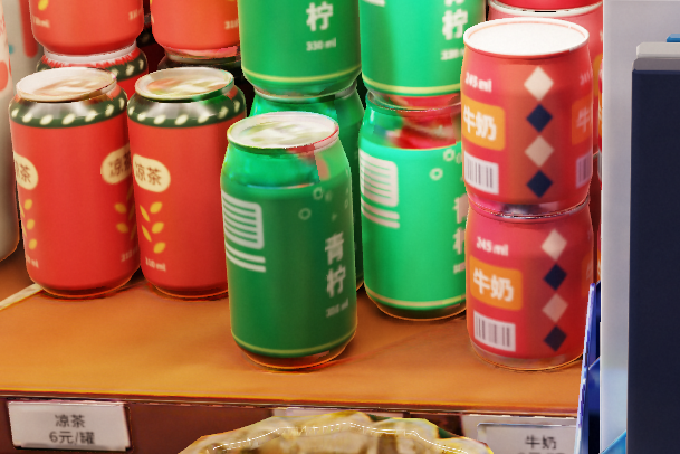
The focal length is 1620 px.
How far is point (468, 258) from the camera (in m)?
0.83
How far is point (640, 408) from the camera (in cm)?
50.2
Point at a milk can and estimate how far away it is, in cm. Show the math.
Location: (528, 172)
Endpoints: (526, 17), (526, 215)
Size in pixels = 215 - 17 = 198 px
Real size ~ 10.4 cm
Distance from the camera = focal length * real size / size in pixels = 1620 * 10.4 / 198 = 85.1 cm
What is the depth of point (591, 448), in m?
0.68
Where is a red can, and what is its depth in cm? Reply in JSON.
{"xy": [75, 20], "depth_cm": 93.1}
